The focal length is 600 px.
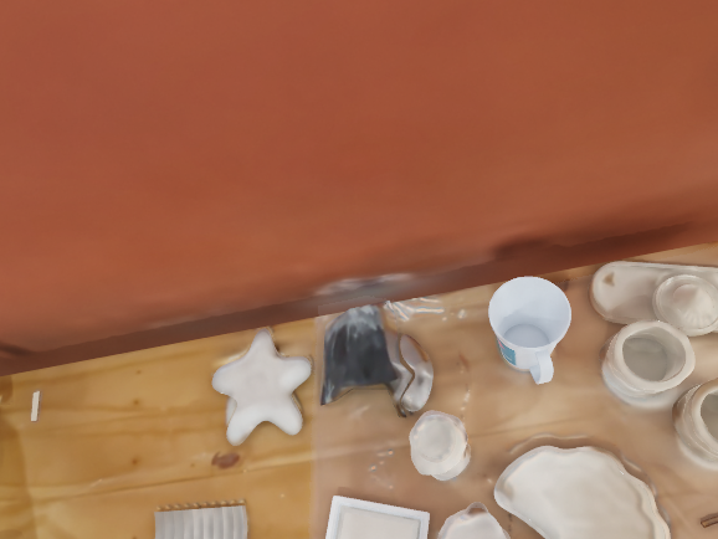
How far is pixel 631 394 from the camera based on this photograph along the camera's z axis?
67.2 centimetres

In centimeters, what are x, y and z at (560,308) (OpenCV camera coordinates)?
(22.7, 4.4, 66.7)

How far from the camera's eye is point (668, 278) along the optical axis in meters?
0.700

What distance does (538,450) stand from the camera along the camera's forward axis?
0.663m

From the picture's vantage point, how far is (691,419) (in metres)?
0.602

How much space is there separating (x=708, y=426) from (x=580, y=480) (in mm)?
151

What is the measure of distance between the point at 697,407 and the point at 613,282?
7.03 inches

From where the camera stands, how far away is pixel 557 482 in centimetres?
65.0

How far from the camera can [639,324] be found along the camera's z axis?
641 mm

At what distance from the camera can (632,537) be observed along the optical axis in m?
0.615

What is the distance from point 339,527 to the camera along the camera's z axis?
2.268 ft

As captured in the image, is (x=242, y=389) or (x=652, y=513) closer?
(x=652, y=513)

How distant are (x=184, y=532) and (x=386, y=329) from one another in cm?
34.9

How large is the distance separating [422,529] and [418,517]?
2.0 cm

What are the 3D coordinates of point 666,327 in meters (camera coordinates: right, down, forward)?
(0.330, 0.062, 0.635)

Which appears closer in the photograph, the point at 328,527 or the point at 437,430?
the point at 437,430
